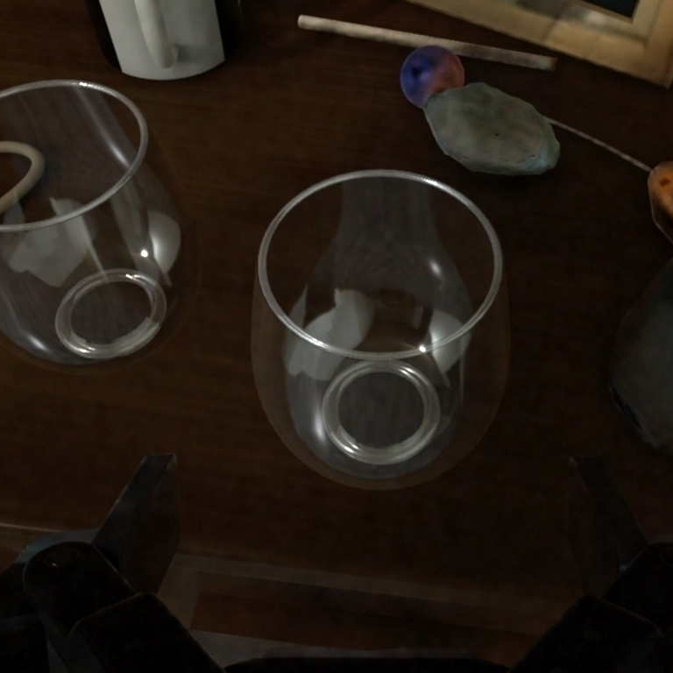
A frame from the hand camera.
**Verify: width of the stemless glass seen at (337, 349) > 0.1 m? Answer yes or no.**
no

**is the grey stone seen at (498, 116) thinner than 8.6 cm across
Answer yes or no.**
yes

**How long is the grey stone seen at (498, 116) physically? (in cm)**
approximately 6 cm

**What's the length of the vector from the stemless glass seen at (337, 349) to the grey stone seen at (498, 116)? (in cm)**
approximately 17 cm

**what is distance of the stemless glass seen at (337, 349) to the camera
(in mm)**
approximately 206 mm

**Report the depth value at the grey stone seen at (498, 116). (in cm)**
approximately 34 cm

